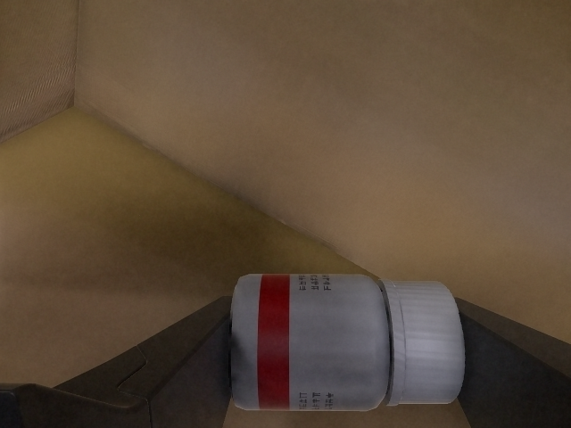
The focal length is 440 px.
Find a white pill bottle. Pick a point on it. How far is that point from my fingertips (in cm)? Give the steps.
Where the fingertips would meet: pixel (329, 318), depth ≈ 10.8 cm
White pill bottle: pixel (304, 333), depth ≈ 8.8 cm
Ahead = object depth - fingertip depth = 8.8 - 10.8 = -2.0 cm
Right of the fingertips ≈ -0.7 cm
Down from the fingertips ≈ -0.2 cm
Straight-line distance = sqrt(ahead^2 + right^2 + down^2) = sqrt((-2.0)^2 + (-0.7)^2 + (-0.2)^2) = 2.1 cm
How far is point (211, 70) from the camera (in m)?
0.15
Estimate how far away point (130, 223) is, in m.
0.15
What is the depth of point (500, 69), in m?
0.12
